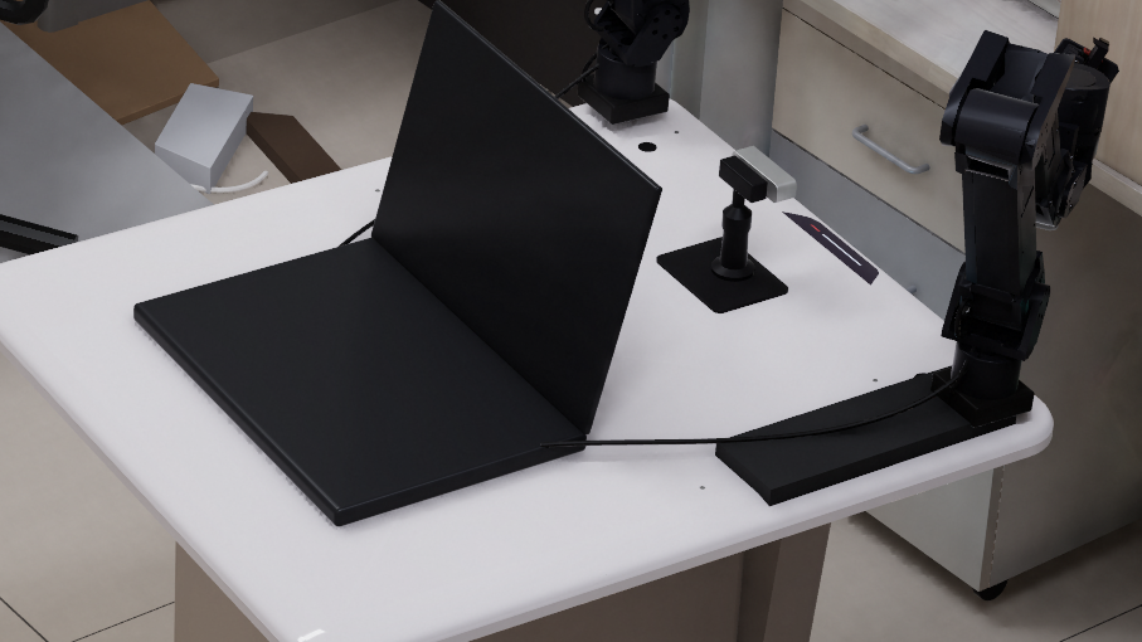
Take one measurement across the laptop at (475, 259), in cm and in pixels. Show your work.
Physical size: about 41.0 cm
Edge pixels: (274, 463), (599, 134)
Apparent size = sqrt((599 - 274)^2 + (463 - 134)^2) = 462 px
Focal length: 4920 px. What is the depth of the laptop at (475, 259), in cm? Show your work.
Depth = focal length * physical size / apparent size = 4920 * 41.0 / 462 = 436.6 cm
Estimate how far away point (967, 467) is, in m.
4.447
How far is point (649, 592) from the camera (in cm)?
461.6
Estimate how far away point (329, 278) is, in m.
4.602
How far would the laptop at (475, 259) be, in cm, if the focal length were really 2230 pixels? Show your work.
Depth = focal length * physical size / apparent size = 2230 * 41.0 / 462 = 197.9 cm
